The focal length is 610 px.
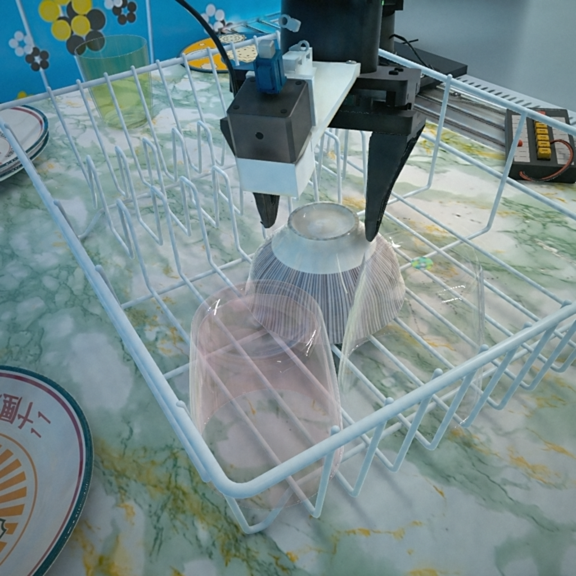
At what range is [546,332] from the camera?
29.4 cm

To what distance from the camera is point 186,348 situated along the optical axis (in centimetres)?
44.1

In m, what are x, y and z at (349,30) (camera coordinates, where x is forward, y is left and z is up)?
(0.325, -0.033, 0.137)

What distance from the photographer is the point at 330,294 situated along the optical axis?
15.09 inches

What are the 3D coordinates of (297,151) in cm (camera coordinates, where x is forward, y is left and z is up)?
(27.8, -0.4, 6.2)

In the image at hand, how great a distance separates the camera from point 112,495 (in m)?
0.352

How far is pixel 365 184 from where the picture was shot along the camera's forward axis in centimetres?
52.2

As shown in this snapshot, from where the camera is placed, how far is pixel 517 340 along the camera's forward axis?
262 millimetres

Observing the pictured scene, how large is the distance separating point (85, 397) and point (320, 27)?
0.275m

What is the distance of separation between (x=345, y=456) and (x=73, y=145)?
1.240ft

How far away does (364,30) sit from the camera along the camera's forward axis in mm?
329

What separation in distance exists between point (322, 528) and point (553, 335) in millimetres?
192

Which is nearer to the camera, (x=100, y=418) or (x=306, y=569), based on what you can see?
(x=306, y=569)

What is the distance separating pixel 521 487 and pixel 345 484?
10.2 centimetres

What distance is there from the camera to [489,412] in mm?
381

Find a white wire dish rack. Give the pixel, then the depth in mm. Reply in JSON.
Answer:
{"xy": [203, 460], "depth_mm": 224}

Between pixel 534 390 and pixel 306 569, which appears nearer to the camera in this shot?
pixel 306 569

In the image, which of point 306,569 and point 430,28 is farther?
point 430,28
